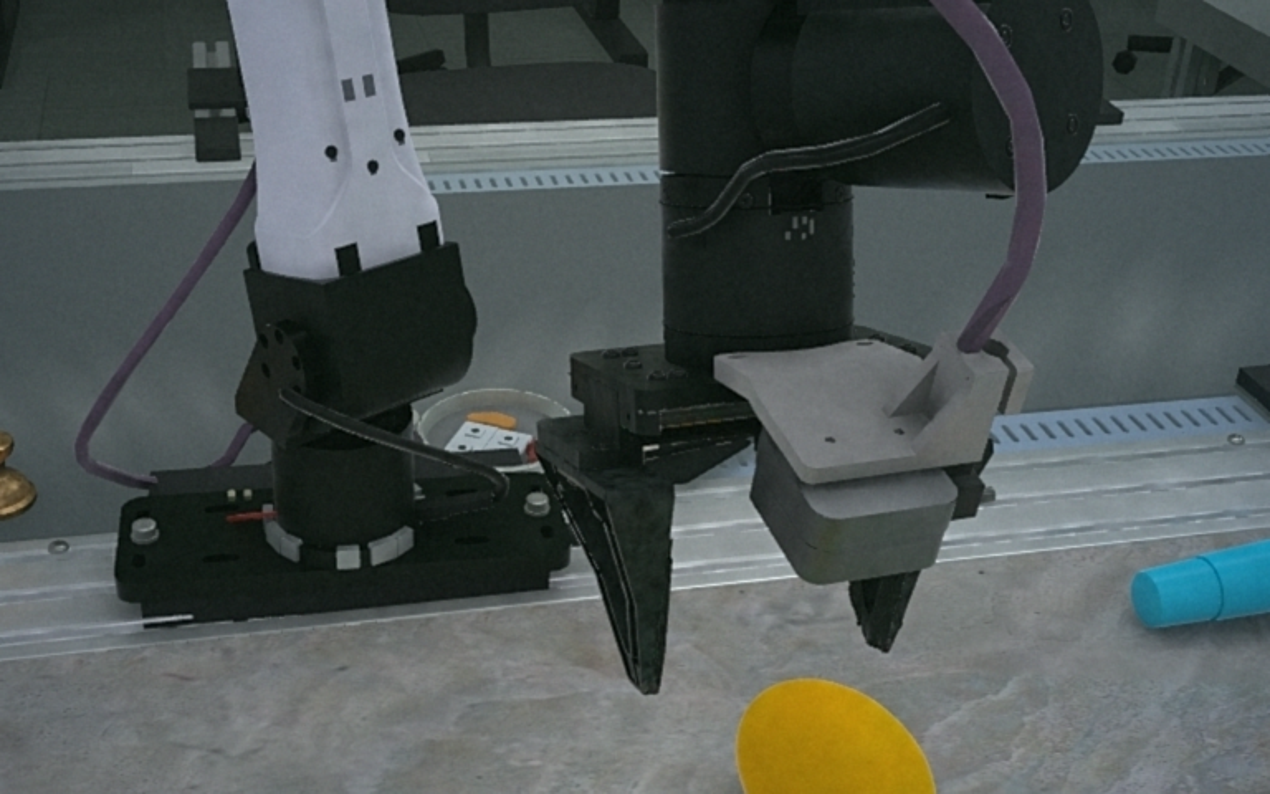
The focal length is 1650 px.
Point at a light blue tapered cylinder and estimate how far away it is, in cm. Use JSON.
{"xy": [1186, 588], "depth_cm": 73.1}
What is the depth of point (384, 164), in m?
0.65
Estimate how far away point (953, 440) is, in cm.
41.9
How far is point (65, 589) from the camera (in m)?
0.74
